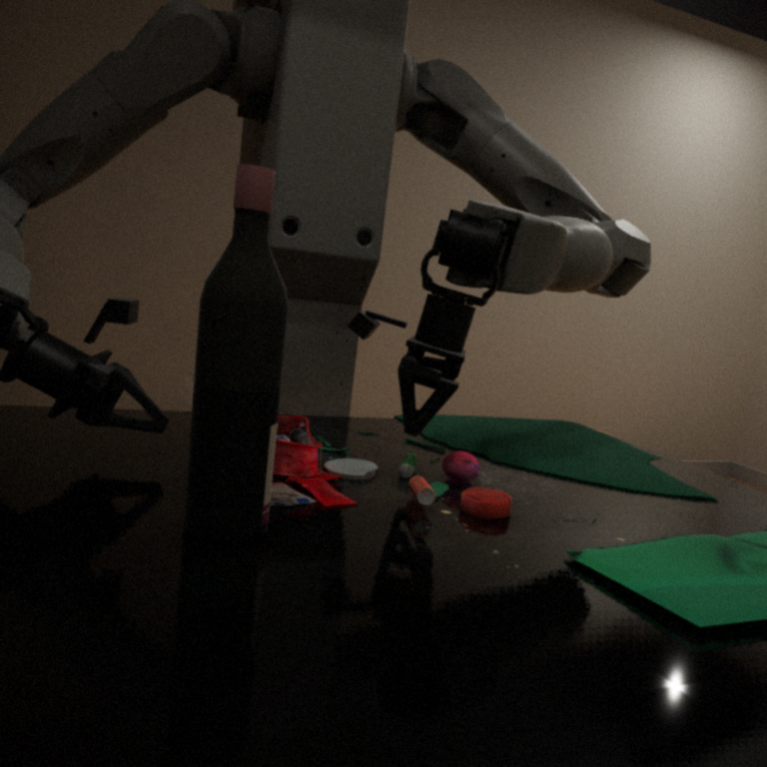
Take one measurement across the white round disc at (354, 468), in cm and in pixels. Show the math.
Physical span ≈ 6.0 cm
Endpoints: (326, 468), (377, 468)
Span in pixels = 377 − 326 = 51 px
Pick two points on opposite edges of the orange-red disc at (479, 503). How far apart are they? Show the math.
Physical span ≈ 5.1 cm
Endpoints: (460, 503), (511, 503)
Span in pixels = 511 − 460 = 51 px
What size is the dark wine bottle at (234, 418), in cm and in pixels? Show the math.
Physical span ≈ 25.9 cm
Endpoints: (224, 542), (251, 210)
Span in pixels = √((251 − 224)² + (542 − 210)²) = 333 px
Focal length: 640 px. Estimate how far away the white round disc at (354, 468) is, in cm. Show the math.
Distance from the camera = focal length × physical span ÷ span in pixels = 640 × 6.0 ÷ 51 = 75.3 cm
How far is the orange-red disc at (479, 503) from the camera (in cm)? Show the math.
Distance from the camera = focal length × physical span ÷ span in pixels = 640 × 5.1 ÷ 51 = 64.0 cm
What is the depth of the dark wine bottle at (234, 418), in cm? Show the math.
Distance from the camera = focal length × physical span ÷ span in pixels = 640 × 25.9 ÷ 333 = 49.8 cm
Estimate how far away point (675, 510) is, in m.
0.75
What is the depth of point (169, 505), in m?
0.58
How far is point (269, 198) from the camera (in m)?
0.49
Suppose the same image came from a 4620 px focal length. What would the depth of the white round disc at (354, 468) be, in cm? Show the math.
Distance from the camera = focal length × physical span ÷ span in pixels = 4620 × 6.0 ÷ 51 = 543.5 cm
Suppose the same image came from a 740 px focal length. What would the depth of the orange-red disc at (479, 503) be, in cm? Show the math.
Distance from the camera = focal length × physical span ÷ span in pixels = 740 × 5.1 ÷ 51 = 74.0 cm
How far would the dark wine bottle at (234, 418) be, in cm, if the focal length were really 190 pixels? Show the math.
Distance from the camera = focal length × physical span ÷ span in pixels = 190 × 25.9 ÷ 333 = 14.8 cm
